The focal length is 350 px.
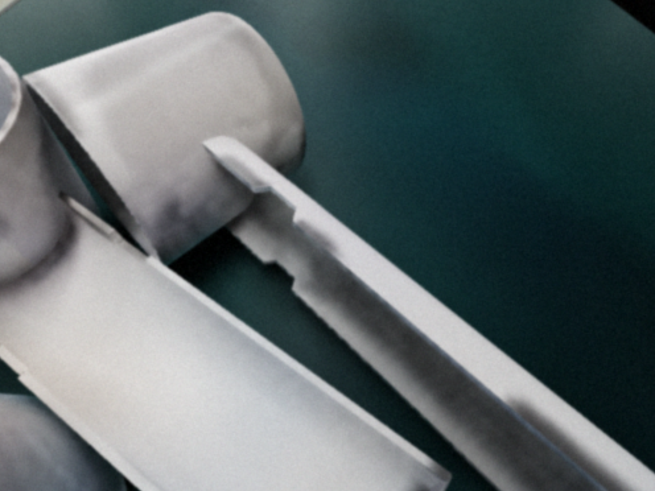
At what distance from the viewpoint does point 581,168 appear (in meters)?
0.140

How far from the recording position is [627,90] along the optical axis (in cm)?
17.1

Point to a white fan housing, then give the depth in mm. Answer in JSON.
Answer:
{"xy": [152, 110], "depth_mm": 75}

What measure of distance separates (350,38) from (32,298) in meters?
0.199

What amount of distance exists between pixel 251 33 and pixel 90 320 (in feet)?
0.271

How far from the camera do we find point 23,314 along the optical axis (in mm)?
79

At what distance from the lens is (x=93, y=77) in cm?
7.3

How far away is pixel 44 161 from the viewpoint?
79mm

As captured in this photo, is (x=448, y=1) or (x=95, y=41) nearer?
(x=95, y=41)

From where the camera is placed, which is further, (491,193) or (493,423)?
(491,193)

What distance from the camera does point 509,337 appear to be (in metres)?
0.100

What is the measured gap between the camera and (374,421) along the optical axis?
74 millimetres

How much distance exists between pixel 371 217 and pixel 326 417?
68mm

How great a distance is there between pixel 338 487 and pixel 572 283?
8.8 centimetres

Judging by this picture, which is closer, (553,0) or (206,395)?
(206,395)

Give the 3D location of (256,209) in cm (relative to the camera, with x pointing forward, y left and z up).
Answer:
(10.5, 2.2, 1.1)

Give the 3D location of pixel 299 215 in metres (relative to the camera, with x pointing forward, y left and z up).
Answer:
(0.072, 0.006, 0.006)

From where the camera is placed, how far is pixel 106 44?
0.200 meters
